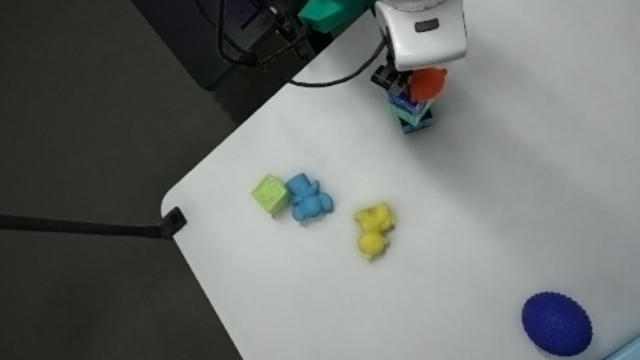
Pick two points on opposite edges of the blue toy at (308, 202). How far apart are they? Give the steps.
Physical size ≈ 8.8 cm
Edges: (296, 175), (316, 217)
Size in the image = √((316 − 296)² + (217 − 175)²) = 47 px
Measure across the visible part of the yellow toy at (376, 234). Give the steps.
Physical size ≈ 7.3 cm
Edges: (367, 209), (382, 249)
Size in the image = √((382 − 367)² + (249 − 209)²) = 43 px
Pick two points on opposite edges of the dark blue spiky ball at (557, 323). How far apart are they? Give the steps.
Physical size ≈ 8.1 cm
Edges: (536, 345), (577, 304)
Size in the image = √((577 − 536)² + (345 − 304)²) = 58 px
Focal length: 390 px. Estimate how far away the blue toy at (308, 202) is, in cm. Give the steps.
Depth = focal length × physical size / size in the image = 390 × 8.8 / 47 = 73.0 cm
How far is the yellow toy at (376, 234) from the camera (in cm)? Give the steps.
Depth = focal length × physical size / size in the image = 390 × 7.3 / 43 = 66.2 cm
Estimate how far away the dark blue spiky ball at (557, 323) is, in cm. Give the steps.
Depth = focal length × physical size / size in the image = 390 × 8.1 / 58 = 54.5 cm
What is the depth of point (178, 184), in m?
0.875
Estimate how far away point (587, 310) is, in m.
0.581
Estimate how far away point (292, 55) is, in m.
1.491
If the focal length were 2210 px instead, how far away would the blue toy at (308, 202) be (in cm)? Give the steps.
Depth = focal length × physical size / size in the image = 2210 × 8.8 / 47 = 413.8 cm
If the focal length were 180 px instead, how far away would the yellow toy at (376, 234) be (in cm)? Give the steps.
Depth = focal length × physical size / size in the image = 180 × 7.3 / 43 = 30.6 cm
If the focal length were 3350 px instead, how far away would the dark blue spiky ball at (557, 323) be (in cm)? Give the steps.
Depth = focal length × physical size / size in the image = 3350 × 8.1 / 58 = 467.8 cm
